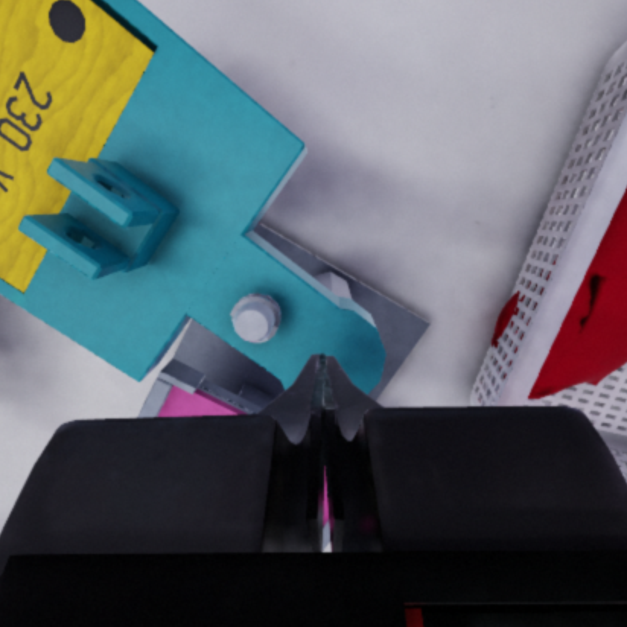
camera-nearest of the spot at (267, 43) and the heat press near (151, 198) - The heat press near (151, 198)
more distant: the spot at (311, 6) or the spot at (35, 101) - The spot at (311, 6)
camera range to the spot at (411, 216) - 29.2 cm
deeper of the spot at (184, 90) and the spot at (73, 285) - The spot at (73, 285)
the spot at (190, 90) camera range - 14.7 cm
